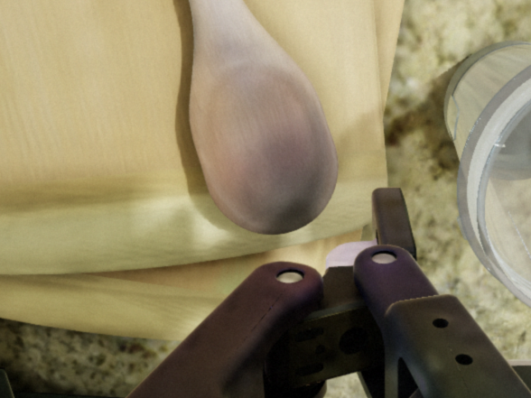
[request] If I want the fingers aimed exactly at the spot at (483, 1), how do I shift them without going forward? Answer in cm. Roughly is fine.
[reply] 4 cm right / 4 cm up
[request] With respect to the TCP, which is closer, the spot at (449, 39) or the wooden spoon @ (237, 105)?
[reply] The wooden spoon @ (237, 105)
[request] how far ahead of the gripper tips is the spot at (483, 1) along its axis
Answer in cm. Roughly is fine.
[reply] Approximately 20 cm
